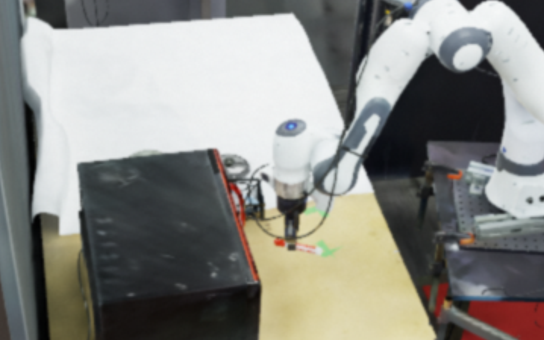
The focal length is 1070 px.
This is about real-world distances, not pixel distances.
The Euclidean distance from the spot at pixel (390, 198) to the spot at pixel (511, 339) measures 2.0 metres.
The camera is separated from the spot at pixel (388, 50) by 2.3 metres.
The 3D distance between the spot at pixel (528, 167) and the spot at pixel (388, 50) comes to 0.6 metres.
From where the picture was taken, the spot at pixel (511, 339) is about 2.1 metres away.
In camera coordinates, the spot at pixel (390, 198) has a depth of 4.1 metres.
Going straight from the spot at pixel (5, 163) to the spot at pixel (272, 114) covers 1.3 metres.
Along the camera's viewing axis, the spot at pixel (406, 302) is 2.7 metres out.
